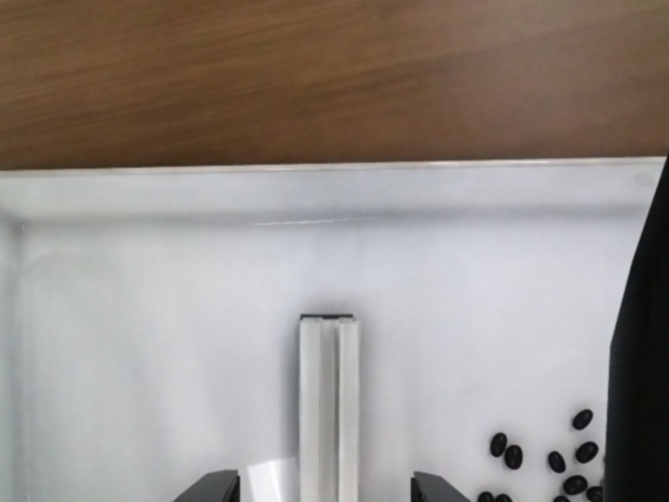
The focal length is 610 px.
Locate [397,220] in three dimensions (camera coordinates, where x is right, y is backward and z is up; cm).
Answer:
(2.3, -22.1, 1.1)

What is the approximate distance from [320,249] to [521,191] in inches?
2.86

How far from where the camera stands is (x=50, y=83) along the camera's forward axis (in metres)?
0.226

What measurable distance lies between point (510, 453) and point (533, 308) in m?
0.053

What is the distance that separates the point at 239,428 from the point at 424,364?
0.235 ft

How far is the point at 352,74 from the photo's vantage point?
22.5 centimetres

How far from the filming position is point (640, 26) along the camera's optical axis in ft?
0.739

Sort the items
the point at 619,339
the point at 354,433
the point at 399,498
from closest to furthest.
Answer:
1. the point at 619,339
2. the point at 354,433
3. the point at 399,498

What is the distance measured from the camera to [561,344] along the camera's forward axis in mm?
221

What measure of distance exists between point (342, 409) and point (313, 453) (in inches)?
0.68

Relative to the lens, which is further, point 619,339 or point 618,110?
point 618,110

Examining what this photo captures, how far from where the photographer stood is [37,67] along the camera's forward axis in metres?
0.226

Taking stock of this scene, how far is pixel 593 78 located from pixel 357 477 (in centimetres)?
16.5

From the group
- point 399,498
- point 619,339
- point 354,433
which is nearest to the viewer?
point 619,339

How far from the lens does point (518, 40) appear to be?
0.739 feet

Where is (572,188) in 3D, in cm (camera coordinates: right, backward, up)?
(8.0, -20.5, 2.1)

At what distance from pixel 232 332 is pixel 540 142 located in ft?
0.436

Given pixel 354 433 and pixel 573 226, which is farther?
pixel 573 226

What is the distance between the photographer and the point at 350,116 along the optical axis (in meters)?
0.225

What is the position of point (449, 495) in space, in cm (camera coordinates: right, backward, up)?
(3.4, -17.5, -7.1)

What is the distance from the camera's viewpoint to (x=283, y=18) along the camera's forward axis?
0.741 ft

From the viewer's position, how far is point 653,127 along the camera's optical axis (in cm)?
22.5

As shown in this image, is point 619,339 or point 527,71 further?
point 527,71
